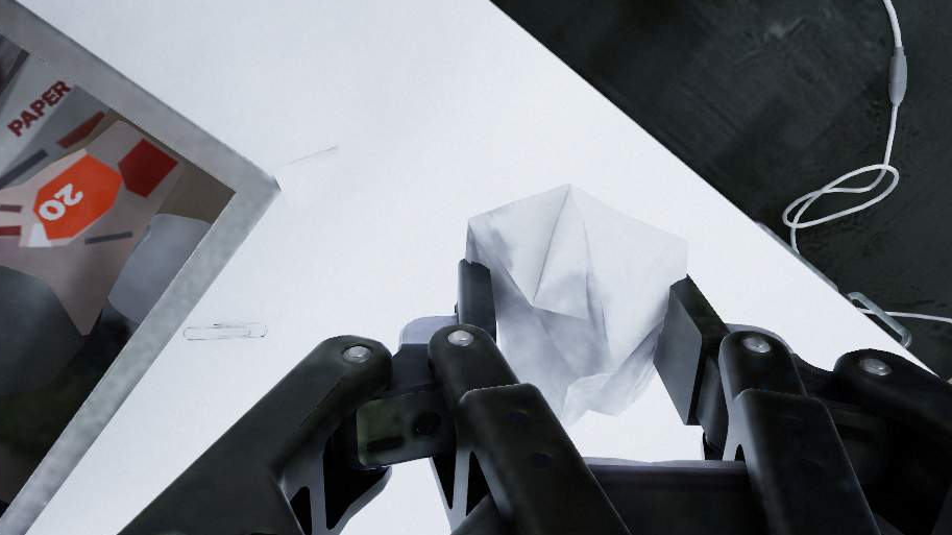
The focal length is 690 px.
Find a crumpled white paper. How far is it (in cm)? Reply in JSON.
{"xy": [592, 306], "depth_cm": 13.7}
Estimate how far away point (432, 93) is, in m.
0.334
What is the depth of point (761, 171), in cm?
125.5
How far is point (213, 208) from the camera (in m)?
0.853
